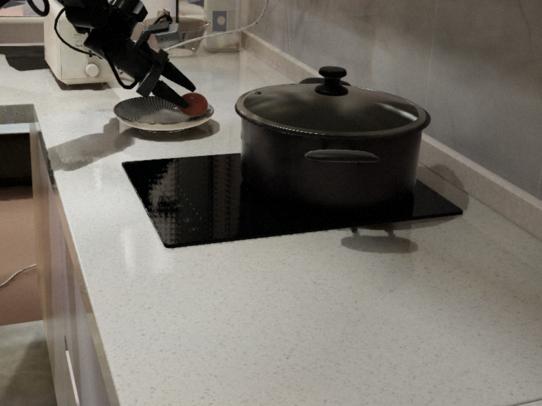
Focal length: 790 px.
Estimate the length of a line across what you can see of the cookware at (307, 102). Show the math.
Physical span ~ 27.0 cm
Edges: (236, 102), (413, 102)
Span in the image = 413 - 236 = 177 px
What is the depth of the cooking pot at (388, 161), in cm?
111.0
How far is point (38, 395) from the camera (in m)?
2.021
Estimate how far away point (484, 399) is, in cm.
70.7
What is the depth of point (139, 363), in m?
0.736
